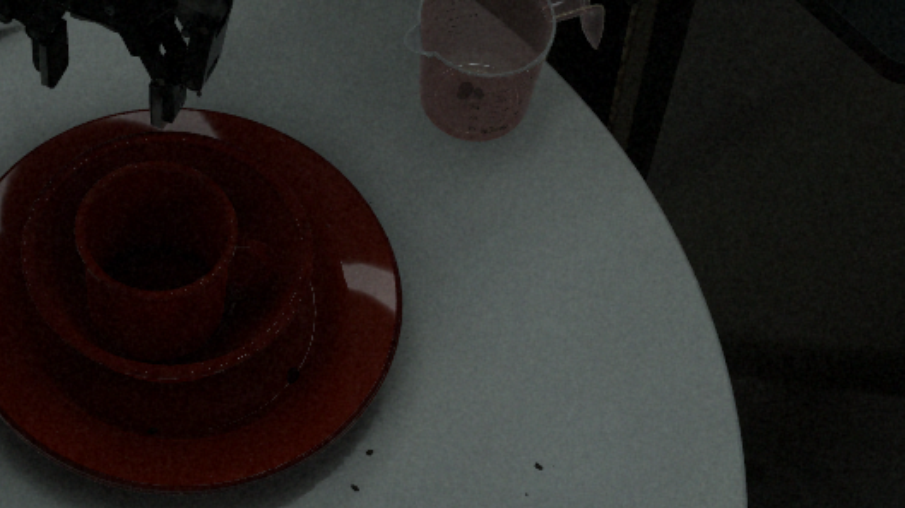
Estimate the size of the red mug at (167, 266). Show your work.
True size ≈ 11.1 cm
Edges: (101, 179), (215, 330)
Size in pixels = √((215 - 101)² + (330 - 179)²) = 189 px
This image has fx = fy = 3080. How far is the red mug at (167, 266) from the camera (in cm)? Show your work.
Depth = focal length × true size / size in pixels = 3080 × 11.1 / 189 = 180.9 cm
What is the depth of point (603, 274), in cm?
185.1
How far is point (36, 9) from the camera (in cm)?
161.7
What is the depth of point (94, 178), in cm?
178.4
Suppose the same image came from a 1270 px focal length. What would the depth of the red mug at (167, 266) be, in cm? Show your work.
Depth = focal length × true size / size in pixels = 1270 × 11.1 / 189 = 74.6 cm
